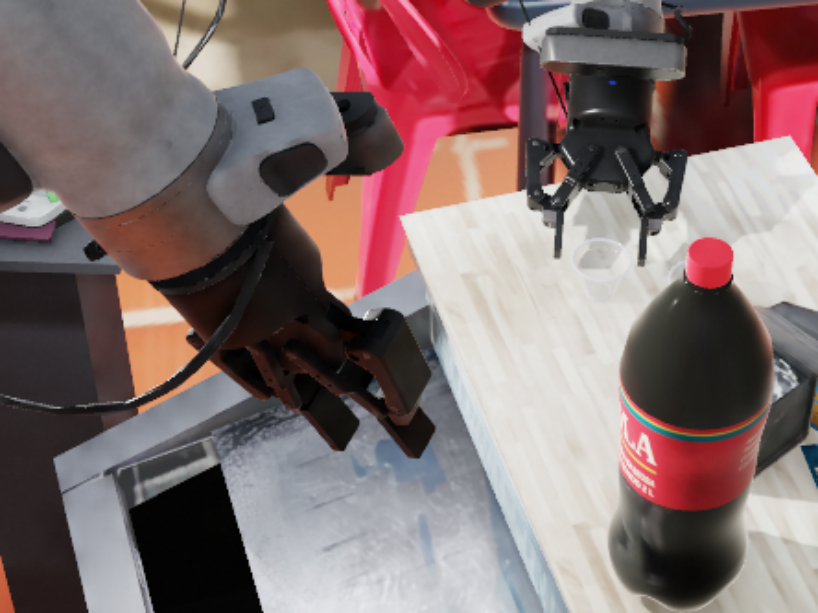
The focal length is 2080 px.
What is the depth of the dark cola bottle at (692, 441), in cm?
144.1
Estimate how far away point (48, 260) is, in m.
1.775
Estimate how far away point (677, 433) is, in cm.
139.4
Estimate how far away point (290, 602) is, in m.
1.727
